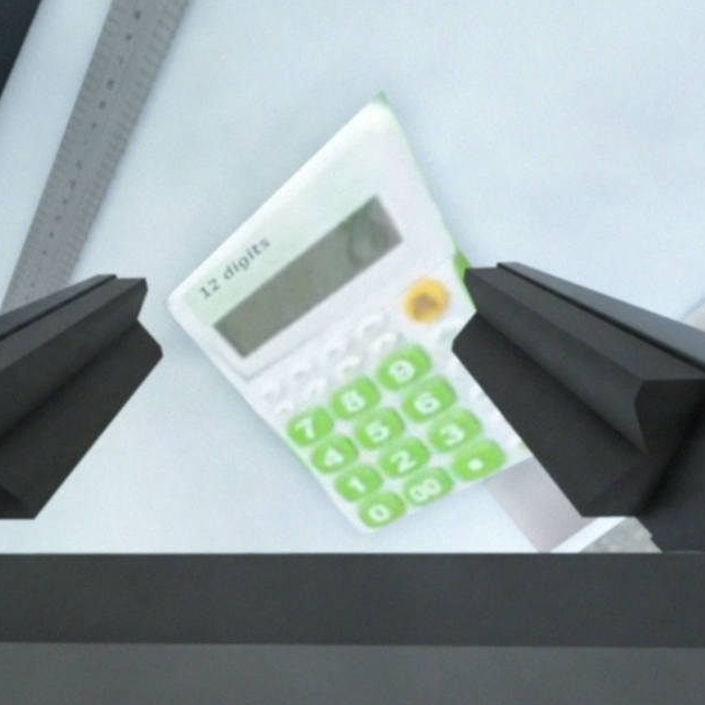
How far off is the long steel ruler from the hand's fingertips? 165 mm.
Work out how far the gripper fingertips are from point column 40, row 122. 195 mm.
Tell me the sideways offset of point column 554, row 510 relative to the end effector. Right by 117 mm.
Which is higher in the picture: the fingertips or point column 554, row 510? The fingertips.
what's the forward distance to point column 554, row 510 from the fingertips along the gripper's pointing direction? 27 mm.
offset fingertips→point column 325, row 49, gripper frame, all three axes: Right by 7 mm, up by 76 mm and forward by 103 mm.
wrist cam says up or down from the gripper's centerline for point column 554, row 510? Down.
